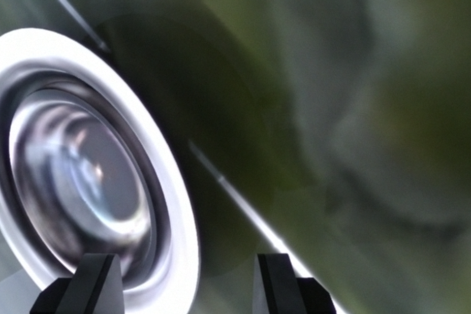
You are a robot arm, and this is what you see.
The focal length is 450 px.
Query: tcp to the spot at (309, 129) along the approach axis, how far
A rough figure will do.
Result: 2 centimetres
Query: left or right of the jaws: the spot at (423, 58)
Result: right
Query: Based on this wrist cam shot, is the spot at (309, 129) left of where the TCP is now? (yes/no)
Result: no
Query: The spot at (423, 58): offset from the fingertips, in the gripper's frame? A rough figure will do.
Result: 5 centimetres to the right, 5 centimetres up, 1 centimetre forward
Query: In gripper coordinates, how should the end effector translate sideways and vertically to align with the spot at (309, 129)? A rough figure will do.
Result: 3 centimetres to the right, 3 centimetres up
